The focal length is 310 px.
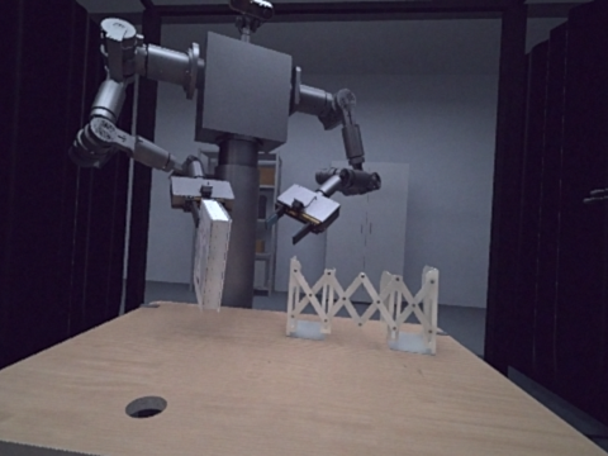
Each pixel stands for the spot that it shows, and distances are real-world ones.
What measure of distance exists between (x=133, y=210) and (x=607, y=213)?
2.382 m

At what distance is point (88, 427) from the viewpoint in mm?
323

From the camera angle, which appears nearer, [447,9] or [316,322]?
[316,322]

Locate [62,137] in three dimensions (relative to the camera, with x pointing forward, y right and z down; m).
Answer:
(1.548, -1.318, -0.493)

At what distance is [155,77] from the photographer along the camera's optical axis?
35.63 inches

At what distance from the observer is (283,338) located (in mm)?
668

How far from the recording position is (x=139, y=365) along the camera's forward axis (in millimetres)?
479

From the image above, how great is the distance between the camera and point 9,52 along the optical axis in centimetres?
124.0

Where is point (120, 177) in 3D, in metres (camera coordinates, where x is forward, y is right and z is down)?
(2.079, -1.319, -0.358)

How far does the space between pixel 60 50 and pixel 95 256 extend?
3.958ft

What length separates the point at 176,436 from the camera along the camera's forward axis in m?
0.328

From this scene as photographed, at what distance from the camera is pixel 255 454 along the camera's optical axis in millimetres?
318

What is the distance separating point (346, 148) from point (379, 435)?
961 mm

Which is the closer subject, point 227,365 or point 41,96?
point 227,365

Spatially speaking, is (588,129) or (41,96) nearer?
(41,96)

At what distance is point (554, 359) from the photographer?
1758mm

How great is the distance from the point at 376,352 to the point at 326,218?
32.5 centimetres
